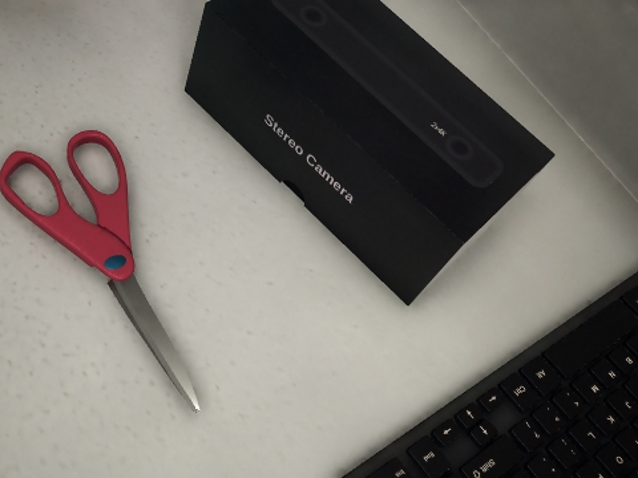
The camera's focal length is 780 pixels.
The distance between the camera and the spot at 549,170 comes out to 571 millimeters.
In the comparison between the scissors seen at 106,244 and the spot at 570,230, the closer to the camera is the scissors seen at 106,244.
Relative to the camera, the spot at 356,244 sits at a depth of 470 millimeters.
Given the spot at 531,357 and the spot at 106,387, the farther one from the lens is the spot at 531,357.
By my estimate, the spot at 352,436 is 417 millimeters from the camera.
